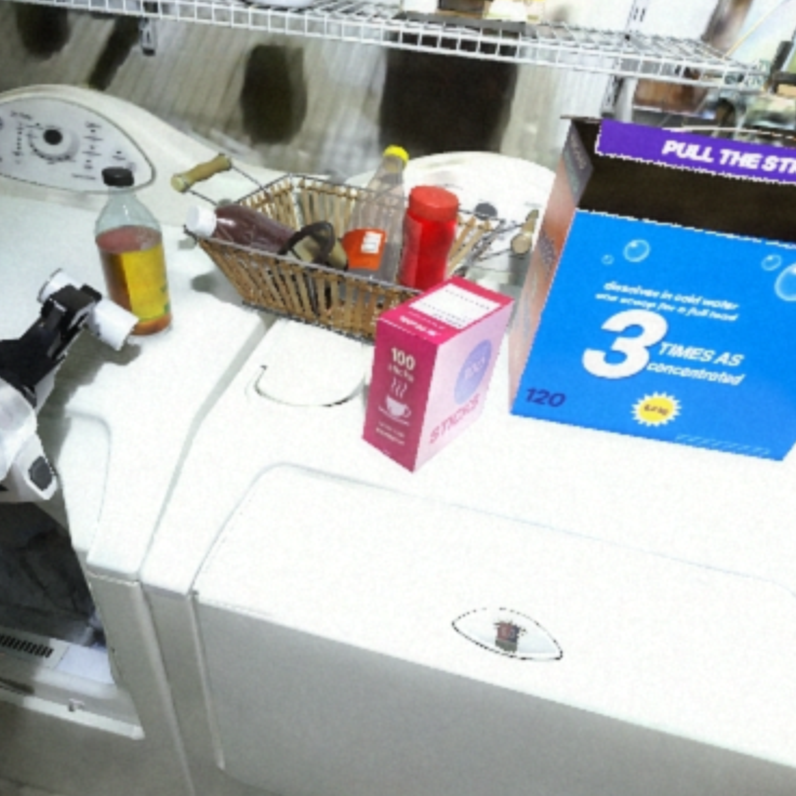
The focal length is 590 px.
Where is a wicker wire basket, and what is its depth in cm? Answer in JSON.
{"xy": [210, 247], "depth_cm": 72.6}
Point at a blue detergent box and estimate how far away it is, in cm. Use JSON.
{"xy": [624, 336], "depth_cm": 56.6}
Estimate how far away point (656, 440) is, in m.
0.637
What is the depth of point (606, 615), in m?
0.517
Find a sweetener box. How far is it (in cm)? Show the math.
Pixel: (409, 386)
Edge pixels: (401, 467), (456, 276)
Span in the image = sqrt((456 - 401)**2 + (467 - 276)**2) = 199 px
True span ~ 19.4 cm
Distance from the camera = focal length * true span / span in the image = 590 * 19.4 / 199 = 57.5 cm
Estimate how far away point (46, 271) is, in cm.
81.7
